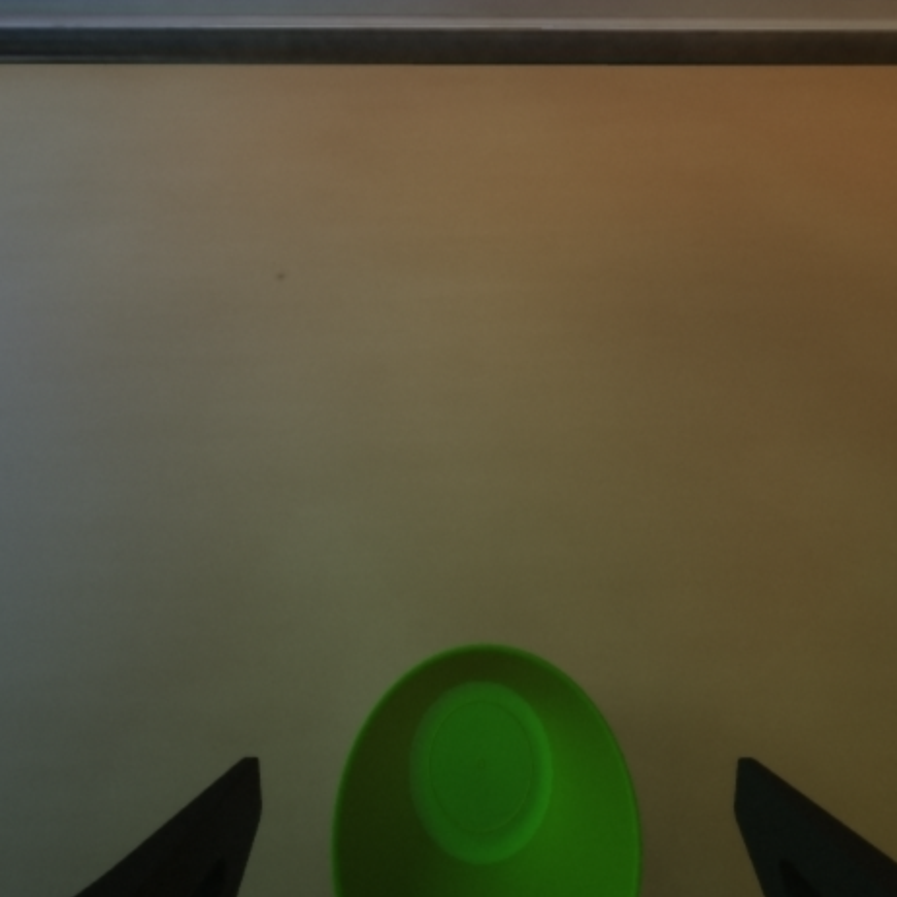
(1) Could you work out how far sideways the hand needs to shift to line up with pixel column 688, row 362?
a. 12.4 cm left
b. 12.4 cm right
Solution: b. 12.4 cm right
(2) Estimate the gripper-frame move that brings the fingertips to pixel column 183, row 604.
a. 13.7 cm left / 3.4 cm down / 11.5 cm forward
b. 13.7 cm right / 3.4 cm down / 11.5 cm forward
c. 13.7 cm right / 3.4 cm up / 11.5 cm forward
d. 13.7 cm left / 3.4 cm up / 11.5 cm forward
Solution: a. 13.7 cm left / 3.4 cm down / 11.5 cm forward
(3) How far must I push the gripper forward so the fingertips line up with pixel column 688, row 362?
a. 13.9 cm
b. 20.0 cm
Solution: b. 20.0 cm
